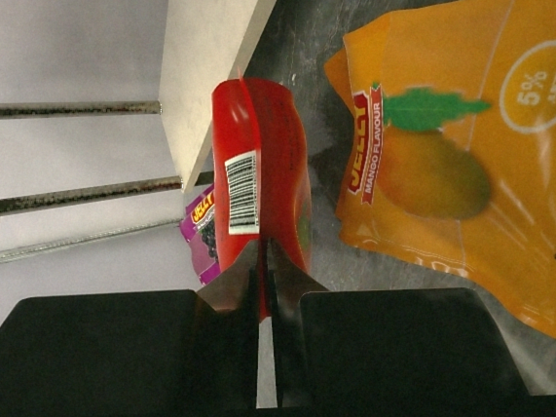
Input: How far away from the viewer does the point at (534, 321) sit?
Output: approx. 12.5 cm
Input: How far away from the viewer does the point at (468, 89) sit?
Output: approx. 11.7 cm
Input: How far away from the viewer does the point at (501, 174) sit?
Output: approx. 11.0 cm
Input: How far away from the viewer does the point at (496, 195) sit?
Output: approx. 11.4 cm
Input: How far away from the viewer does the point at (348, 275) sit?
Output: approx. 30.0 cm
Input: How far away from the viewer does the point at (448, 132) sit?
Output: approx. 12.6 cm
